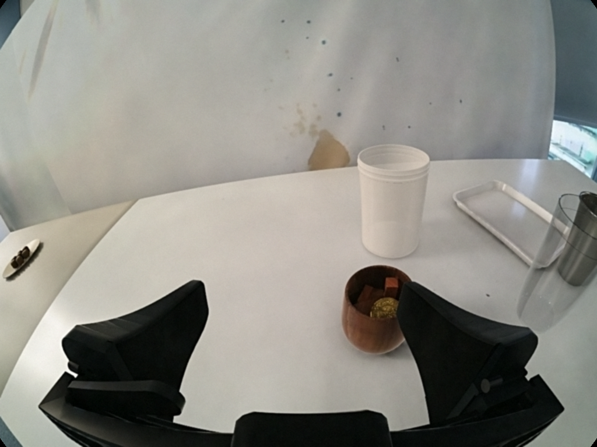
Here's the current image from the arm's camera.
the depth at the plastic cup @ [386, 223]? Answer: 0.320m
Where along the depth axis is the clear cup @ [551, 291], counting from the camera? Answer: 0.159m
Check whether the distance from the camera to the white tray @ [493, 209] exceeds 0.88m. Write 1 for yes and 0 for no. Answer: 0
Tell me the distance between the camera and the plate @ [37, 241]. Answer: 0.631m
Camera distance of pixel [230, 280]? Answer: 0.371m
